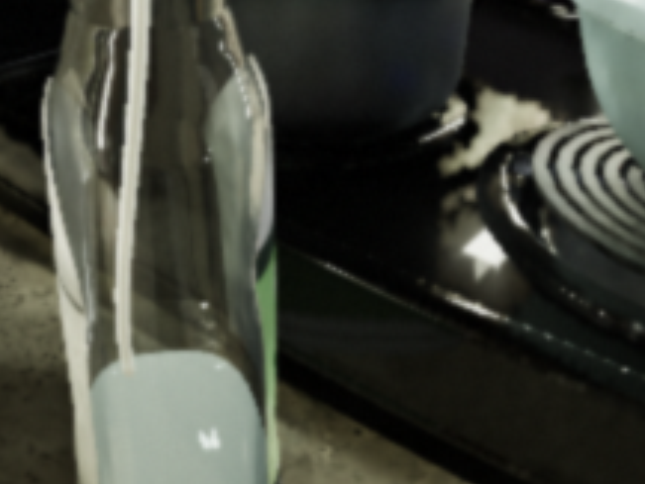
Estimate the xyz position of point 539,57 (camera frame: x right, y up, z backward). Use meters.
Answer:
(0.164, 0.134, -0.547)

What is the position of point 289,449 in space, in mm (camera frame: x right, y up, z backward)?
(-11, -77, -278)

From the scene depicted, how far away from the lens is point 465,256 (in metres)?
0.31

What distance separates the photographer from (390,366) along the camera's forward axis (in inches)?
10.80

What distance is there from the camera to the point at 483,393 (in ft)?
0.83

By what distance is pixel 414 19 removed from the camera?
32.3 centimetres

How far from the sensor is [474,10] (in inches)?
25.99

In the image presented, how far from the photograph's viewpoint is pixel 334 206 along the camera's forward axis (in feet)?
1.11

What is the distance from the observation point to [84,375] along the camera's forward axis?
194 millimetres

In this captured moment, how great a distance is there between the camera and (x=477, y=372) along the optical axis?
0.25 m
